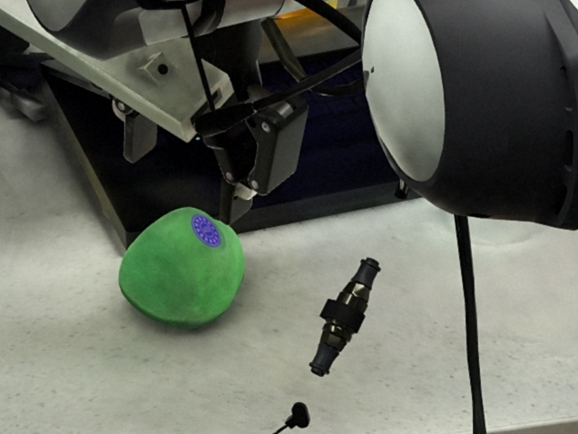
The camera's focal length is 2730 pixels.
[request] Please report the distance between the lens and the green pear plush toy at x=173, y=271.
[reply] 1.61 m.
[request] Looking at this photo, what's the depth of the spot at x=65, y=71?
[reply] 1.81 m.
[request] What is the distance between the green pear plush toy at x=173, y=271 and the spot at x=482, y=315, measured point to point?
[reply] 0.19 m.
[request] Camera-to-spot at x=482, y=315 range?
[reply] 1.64 m.
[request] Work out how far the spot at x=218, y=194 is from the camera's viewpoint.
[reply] 1.73 m.
